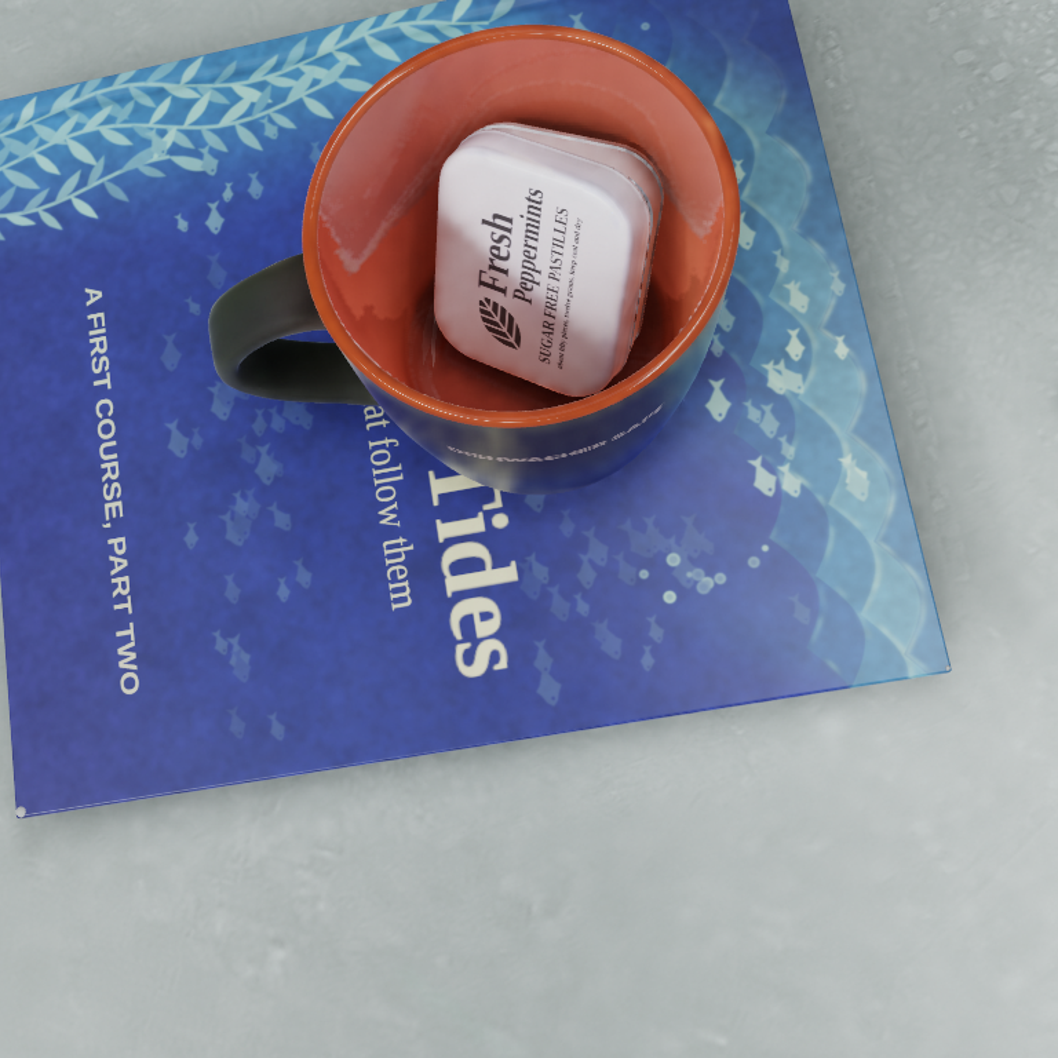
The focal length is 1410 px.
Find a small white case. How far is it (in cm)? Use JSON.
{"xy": [503, 230], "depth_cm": 32.0}
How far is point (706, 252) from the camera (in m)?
0.302
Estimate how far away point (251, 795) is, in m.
0.388
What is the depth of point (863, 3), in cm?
41.6
